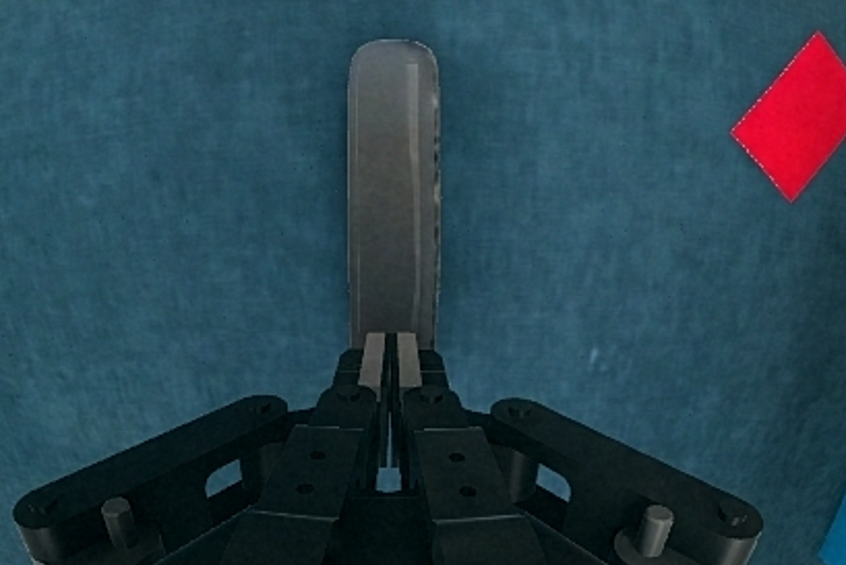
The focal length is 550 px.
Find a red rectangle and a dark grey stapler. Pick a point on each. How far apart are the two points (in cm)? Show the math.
Red rectangle: at (811, 81), depth: about 17.2 cm
Dark grey stapler: at (396, 176), depth: about 15.5 cm
Difference across the image: about 18.9 cm
Depth difference = 17.2 - 15.5 = 1.7 cm
Total distance = sqrt(difference across the image^2 + depth difference^2) = sqrt(18.9^2 + 1.7^2) = 19.0 cm
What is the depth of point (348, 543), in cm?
7.4
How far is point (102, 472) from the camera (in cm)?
8.4
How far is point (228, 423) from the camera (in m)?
0.103
